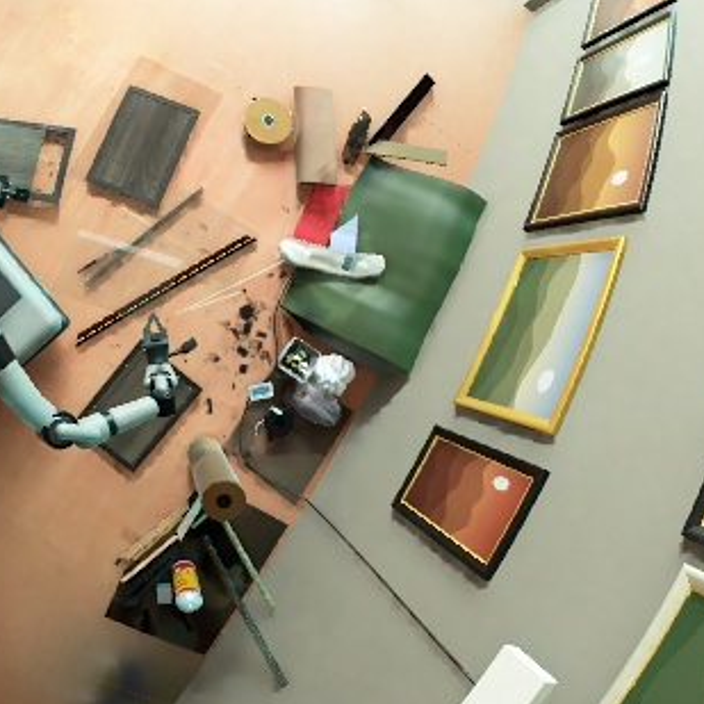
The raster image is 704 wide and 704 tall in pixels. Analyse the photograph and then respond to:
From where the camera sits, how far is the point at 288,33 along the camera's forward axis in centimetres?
166.1

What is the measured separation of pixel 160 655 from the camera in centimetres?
167.8

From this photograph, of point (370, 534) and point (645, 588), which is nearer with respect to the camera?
point (645, 588)

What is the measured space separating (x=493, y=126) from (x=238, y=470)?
1617 millimetres

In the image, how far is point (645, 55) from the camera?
47.88 inches

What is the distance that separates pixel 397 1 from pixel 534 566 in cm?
197.7

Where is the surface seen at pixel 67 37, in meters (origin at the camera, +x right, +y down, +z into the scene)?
(-0.896, -1.063, 1.377)

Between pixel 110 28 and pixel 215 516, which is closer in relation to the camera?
pixel 215 516

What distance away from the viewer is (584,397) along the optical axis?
101.6cm

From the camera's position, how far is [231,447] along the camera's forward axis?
1.699 meters

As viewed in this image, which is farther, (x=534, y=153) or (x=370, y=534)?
(x=534, y=153)

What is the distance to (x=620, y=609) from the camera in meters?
0.708

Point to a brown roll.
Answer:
[213,463]

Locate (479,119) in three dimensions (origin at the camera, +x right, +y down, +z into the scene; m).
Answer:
(0.545, -0.902, 1.971)

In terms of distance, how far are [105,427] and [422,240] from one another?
111.6cm

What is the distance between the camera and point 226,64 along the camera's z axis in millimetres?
1591

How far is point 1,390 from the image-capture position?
0.914 meters

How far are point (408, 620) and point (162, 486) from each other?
0.940 meters
